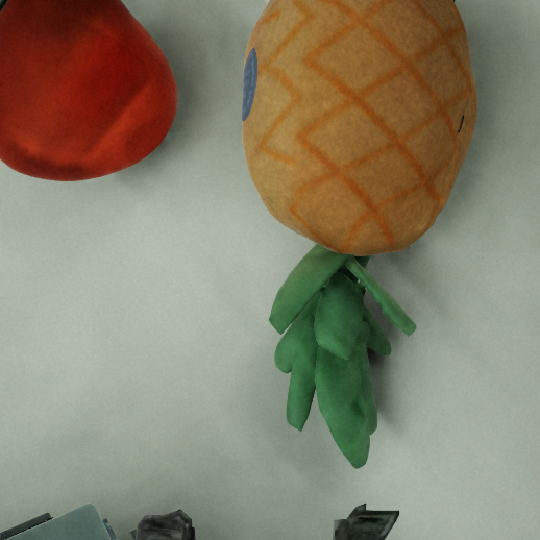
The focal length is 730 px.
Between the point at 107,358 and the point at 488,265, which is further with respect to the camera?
the point at 107,358

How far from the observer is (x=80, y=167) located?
28.5cm

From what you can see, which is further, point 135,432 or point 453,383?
point 135,432

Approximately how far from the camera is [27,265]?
0.351 metres

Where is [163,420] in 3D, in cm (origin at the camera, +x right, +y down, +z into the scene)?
(-4.7, 6.7, 32.5)

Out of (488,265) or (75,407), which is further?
(75,407)

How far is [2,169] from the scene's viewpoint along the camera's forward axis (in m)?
0.358

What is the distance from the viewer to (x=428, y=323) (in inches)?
11.37

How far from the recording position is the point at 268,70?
23.6 cm

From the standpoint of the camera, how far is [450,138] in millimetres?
241

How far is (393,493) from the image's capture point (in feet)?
0.955

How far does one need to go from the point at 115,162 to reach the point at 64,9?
5.8 centimetres

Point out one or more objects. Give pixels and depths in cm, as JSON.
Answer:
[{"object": "red toy apple", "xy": [40, 79], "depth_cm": 26.4}, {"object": "pineapple plushy", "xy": [344, 49], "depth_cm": 22.0}]

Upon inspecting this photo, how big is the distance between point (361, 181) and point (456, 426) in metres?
0.113

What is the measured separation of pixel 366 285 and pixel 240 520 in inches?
4.91

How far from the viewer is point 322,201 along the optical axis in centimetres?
23.3

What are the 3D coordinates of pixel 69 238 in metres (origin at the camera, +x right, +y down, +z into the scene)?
(-0.094, -0.015, 0.344)

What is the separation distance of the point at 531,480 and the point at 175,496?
0.489 ft
